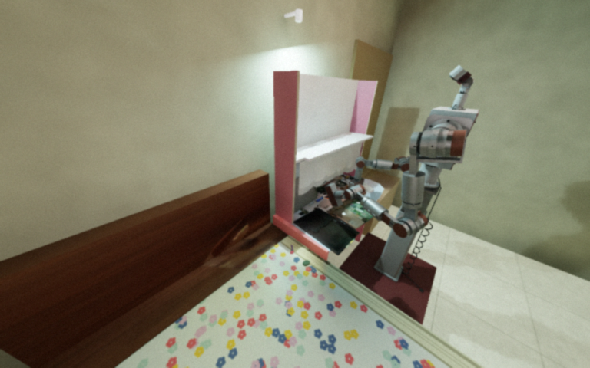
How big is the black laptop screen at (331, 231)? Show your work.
Actual span ~ 36.1 cm
Opposite edges: (307, 213), (349, 244)
Apparent span = sqrt((349 - 307)**2 + (244 - 213)**2) = 52 px
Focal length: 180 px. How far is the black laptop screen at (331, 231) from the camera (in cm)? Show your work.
Depth = focal length * actual span / apparent span = 180 * 36.1 / 52 = 125.0 cm
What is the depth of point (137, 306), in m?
0.835
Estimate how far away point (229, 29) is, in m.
0.815
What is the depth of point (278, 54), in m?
1.046
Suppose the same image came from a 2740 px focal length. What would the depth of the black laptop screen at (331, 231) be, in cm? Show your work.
Depth = focal length * actual span / apparent span = 2740 * 36.1 / 52 = 1902.2 cm
